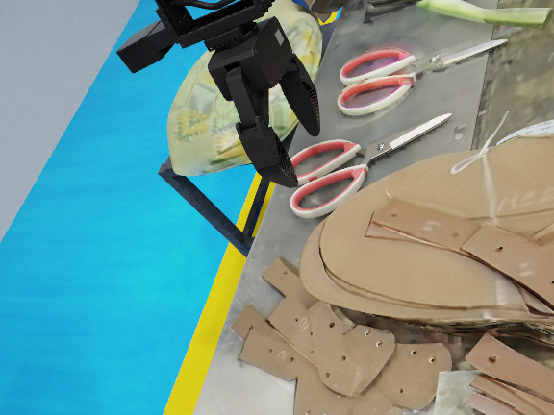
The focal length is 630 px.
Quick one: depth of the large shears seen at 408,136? Approximately 73.4 centimetres.
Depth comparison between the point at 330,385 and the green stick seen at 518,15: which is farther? It would be the green stick seen at 518,15.
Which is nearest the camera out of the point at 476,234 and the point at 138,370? The point at 476,234 sits closer.
